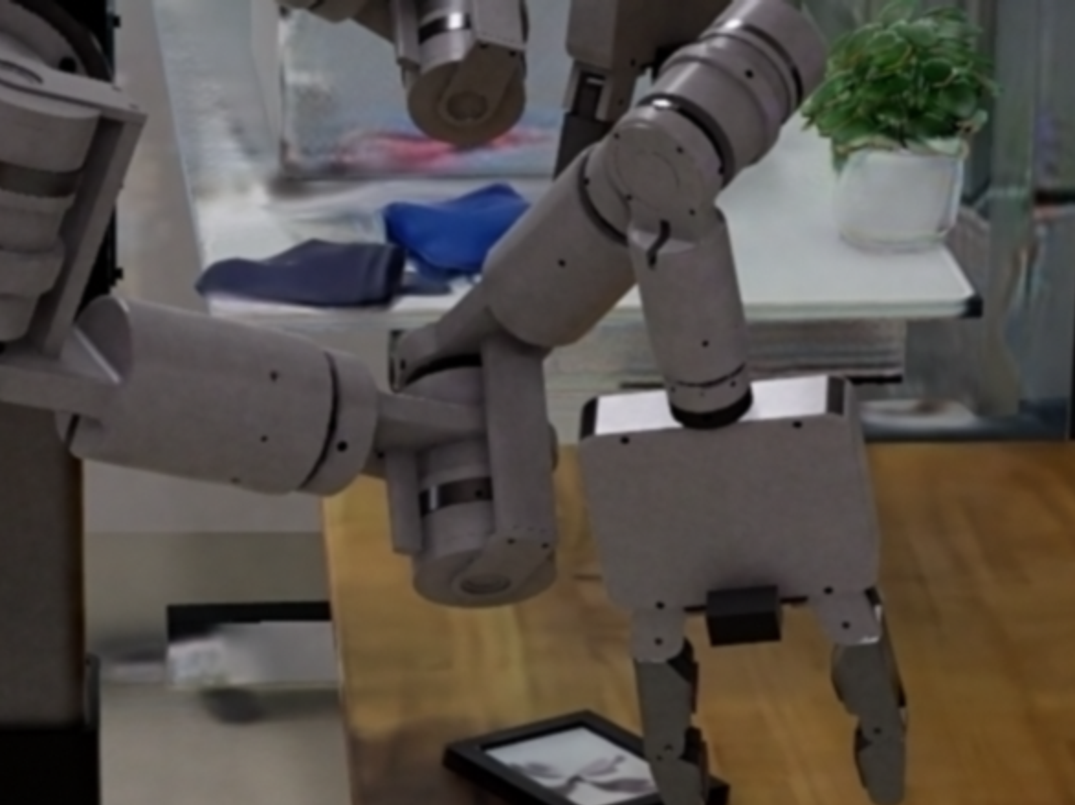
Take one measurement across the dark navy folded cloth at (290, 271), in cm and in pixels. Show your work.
True size: about 15.7 cm
Edge pixels: (207, 267), (403, 277)
Size in the image = sqrt((403 - 207)^2 + (277 - 267)^2) = 196 px
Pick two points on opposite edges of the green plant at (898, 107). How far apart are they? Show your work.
True size: about 20.6 cm
Edge pixels: (850, 239), (936, 7)
Size in the image = sqrt((936 - 850)^2 + (239 - 7)^2) = 247 px
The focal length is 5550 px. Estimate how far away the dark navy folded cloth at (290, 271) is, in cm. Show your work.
Depth = focal length * true size / size in the image = 5550 * 15.7 / 196 = 444.6 cm
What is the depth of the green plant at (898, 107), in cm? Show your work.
Depth = focal length * true size / size in the image = 5550 * 20.6 / 247 = 462.9 cm
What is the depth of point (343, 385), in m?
3.132
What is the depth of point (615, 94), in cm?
382.7
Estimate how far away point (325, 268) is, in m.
4.448
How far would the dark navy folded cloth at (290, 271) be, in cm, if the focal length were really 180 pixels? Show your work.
Depth = focal length * true size / size in the image = 180 * 15.7 / 196 = 14.4 cm
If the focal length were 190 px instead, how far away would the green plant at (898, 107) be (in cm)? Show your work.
Depth = focal length * true size / size in the image = 190 * 20.6 / 247 = 15.8 cm
